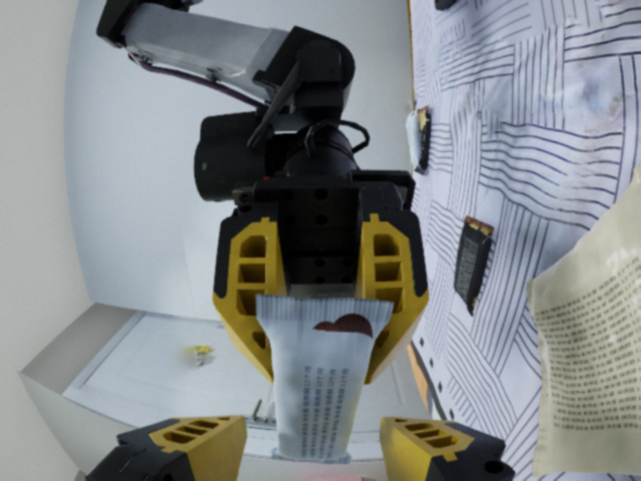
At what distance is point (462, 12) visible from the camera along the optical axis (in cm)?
26.0

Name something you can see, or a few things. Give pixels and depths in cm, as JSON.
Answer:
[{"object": "black cracker pack", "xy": [476, 256], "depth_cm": 28.3}, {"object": "white snack bar", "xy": [304, 363], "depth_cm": 8.4}]

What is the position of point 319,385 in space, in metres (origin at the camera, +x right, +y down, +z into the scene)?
(0.000, 0.049, 0.088)

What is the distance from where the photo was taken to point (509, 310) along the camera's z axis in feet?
0.76

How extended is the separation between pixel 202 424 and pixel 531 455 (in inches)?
10.46

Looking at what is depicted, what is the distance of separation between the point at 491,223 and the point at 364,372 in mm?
263

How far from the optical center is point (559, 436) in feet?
0.36

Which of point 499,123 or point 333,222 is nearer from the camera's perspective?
point 333,222

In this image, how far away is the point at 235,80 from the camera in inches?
8.54

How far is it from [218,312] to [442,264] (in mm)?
378

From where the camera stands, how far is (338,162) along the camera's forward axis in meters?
0.17

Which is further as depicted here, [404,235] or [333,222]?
[333,222]

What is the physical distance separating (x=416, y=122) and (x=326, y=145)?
32.6 centimetres

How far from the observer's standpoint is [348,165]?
0.578 feet

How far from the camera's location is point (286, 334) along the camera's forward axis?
0.08 metres

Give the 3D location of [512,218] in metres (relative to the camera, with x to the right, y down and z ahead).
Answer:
(0.180, -0.020, 0.227)

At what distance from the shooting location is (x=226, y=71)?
0.676 ft
